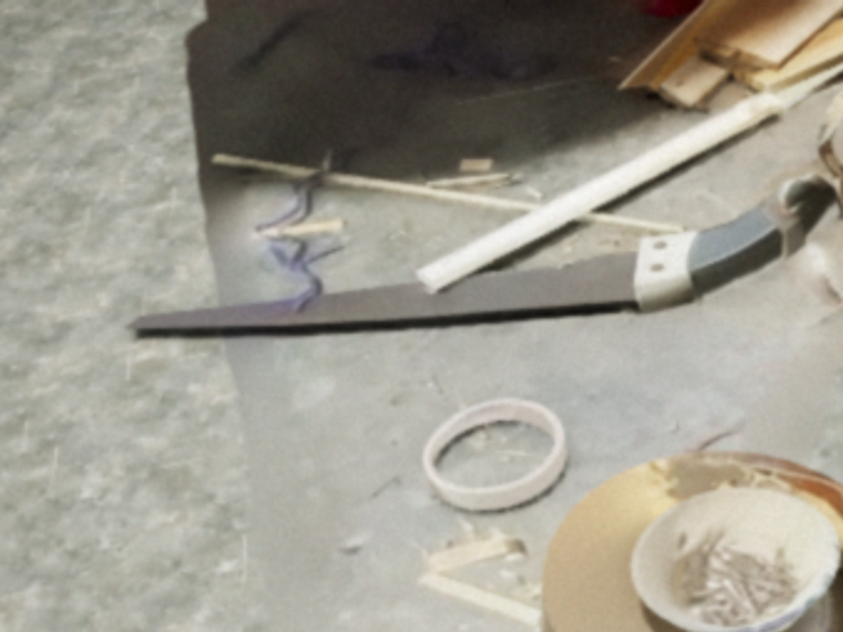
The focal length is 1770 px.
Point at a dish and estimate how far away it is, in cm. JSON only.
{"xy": [727, 578], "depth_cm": 72.3}
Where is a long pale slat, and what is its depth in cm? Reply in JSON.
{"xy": [501, 245], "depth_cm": 127.5}
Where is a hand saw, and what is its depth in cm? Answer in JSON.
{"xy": [754, 237], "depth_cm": 121.5}
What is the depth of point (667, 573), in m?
0.728
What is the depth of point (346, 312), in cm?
126.6
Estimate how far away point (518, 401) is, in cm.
114.4
